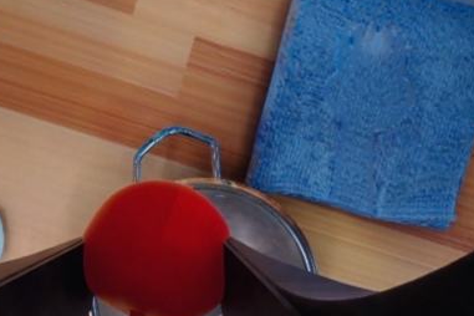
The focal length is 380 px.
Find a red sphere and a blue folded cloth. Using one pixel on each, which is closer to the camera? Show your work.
Red sphere: at (167, 274), depth ≈ 9.4 cm
Blue folded cloth: at (382, 51), depth ≈ 17.1 cm
Depths: 9.4 < 17.1
Closer: red sphere
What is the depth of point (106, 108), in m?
0.181
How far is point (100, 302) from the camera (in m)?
0.162
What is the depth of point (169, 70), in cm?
17.9
